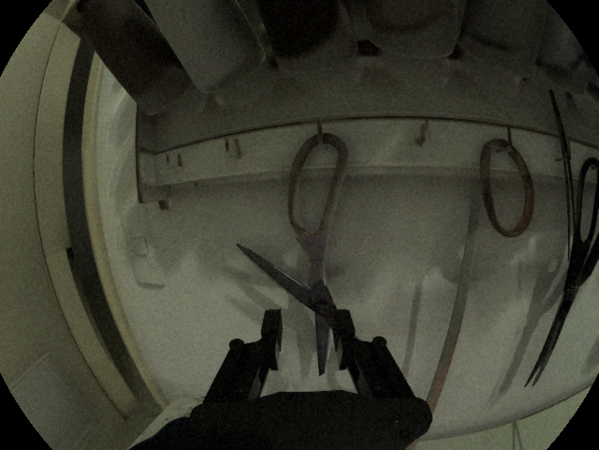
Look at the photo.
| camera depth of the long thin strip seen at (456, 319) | 141 mm |
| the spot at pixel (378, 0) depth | 71 mm |
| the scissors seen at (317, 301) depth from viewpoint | 172 mm |
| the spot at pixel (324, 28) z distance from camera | 90 mm |
